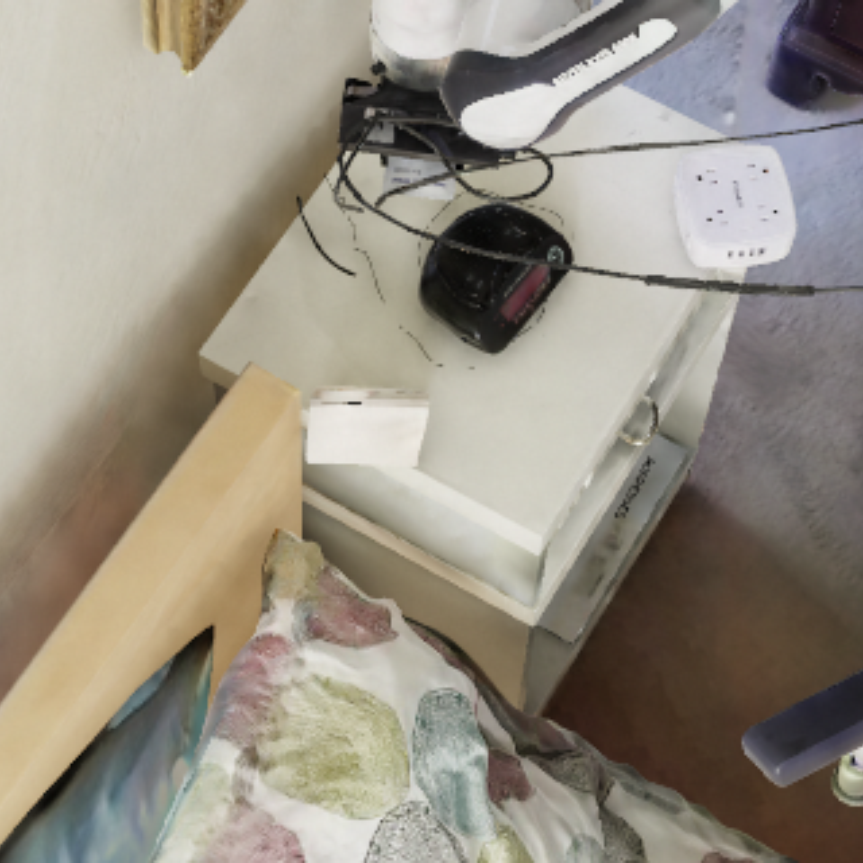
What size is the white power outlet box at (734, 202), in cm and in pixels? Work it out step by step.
Actual span ~ 11.6 cm
Edge pixels: (734, 145), (734, 266)
Span in the image = 266 - 145 = 121 px
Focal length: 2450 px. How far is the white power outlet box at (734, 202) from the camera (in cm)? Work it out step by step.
Depth = focal length * actual span / span in the image = 2450 * 11.6 / 121 = 234.9 cm
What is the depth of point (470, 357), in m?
2.228
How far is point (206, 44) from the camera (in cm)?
184.9
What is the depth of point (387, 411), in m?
2.125
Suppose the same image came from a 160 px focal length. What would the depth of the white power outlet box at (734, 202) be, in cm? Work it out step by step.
Depth = focal length * actual span / span in the image = 160 * 11.6 / 121 = 15.3 cm
